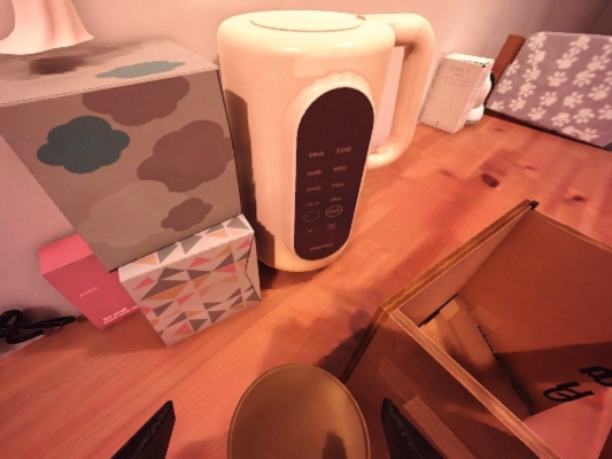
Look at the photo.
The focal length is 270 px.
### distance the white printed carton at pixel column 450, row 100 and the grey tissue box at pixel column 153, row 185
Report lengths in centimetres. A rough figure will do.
68 centimetres

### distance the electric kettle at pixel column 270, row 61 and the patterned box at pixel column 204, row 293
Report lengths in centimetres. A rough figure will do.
20 centimetres

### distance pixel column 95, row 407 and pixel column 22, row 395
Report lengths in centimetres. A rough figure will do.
7 centimetres

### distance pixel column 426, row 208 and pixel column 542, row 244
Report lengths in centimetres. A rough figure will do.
28 centimetres

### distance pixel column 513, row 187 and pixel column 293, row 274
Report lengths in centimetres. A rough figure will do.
45 centimetres

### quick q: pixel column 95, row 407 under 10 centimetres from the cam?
No

